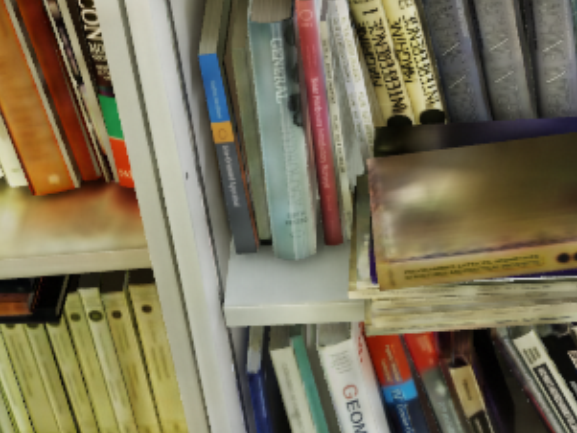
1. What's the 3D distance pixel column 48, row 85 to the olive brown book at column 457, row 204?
0.41 m
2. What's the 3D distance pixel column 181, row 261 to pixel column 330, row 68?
0.22 m
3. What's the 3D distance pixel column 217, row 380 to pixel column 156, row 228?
0.18 m
